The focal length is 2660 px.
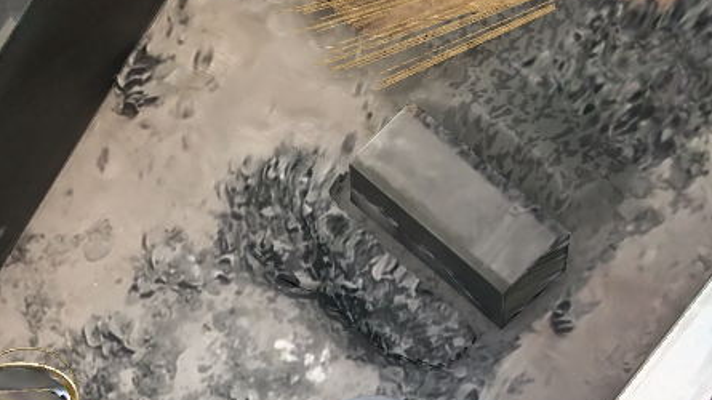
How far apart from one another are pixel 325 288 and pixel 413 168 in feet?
0.466

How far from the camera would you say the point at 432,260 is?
2486mm

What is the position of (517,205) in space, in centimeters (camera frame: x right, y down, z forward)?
(14.8, 0.5, 244.2)

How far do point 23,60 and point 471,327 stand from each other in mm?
482

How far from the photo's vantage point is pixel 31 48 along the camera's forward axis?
237.3 centimetres

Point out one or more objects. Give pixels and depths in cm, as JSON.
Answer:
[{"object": "straw broom", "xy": [368, 5], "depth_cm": 261.0}, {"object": "grey metal block", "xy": [415, 170], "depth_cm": 246.1}]

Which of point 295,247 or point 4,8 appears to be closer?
point 4,8

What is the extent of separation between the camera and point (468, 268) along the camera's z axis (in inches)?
95.76

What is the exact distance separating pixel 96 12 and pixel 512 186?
419 millimetres

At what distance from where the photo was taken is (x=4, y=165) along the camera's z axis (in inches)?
95.63

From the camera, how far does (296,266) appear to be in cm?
250.3

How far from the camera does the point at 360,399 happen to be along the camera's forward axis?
1.742 meters

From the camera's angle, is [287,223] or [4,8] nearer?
[4,8]

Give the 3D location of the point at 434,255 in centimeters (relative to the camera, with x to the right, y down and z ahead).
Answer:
(7.3, 5.1, 247.4)

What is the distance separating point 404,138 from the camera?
2475mm

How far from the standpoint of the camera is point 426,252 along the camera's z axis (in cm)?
248.4

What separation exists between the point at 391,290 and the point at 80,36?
0.372m
